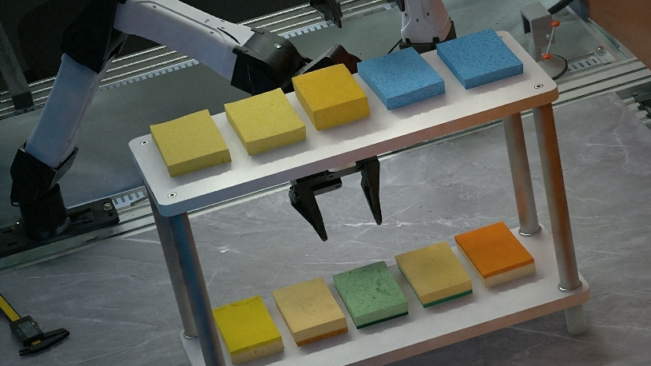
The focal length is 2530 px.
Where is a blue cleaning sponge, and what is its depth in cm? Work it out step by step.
Location: (478, 58)
Opposite edges: (448, 67), (510, 49)
Span in pixels = √((510 − 448)² + (67 − 49)²) = 65 px
Real span ≈ 8.0 cm
Depth = focal length × real span / span in pixels = 2530 × 8.0 / 65 = 311.4 cm
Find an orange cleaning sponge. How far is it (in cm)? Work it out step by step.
Location: (503, 251)
Opposite edges: (467, 262), (522, 245)
Span in pixels = √((522 − 467)² + (262 − 245)²) = 58 px
Real span ≈ 7.5 cm
Depth = focal length × real span / span in pixels = 2530 × 7.5 / 58 = 327.2 cm
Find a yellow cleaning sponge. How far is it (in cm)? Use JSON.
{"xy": [320, 97], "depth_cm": 305.3}
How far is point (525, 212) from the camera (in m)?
3.285
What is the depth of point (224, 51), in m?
3.298
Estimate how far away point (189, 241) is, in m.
2.981
